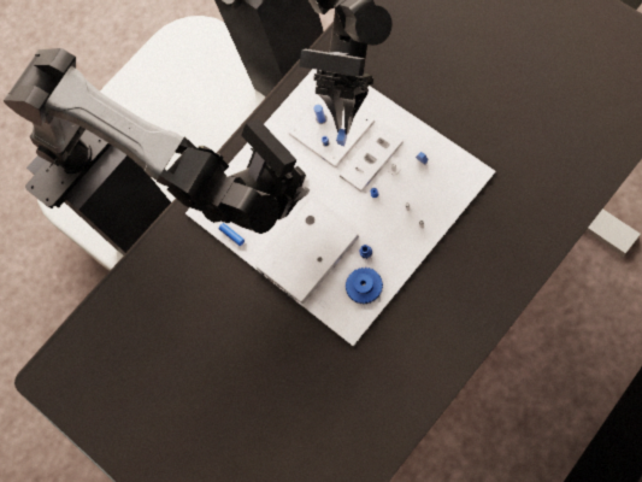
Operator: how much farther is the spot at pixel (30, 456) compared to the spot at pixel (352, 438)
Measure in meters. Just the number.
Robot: 0.87
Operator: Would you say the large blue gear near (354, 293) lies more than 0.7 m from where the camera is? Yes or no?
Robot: yes
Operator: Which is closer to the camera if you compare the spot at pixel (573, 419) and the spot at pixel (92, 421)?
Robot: spot at pixel (92, 421)
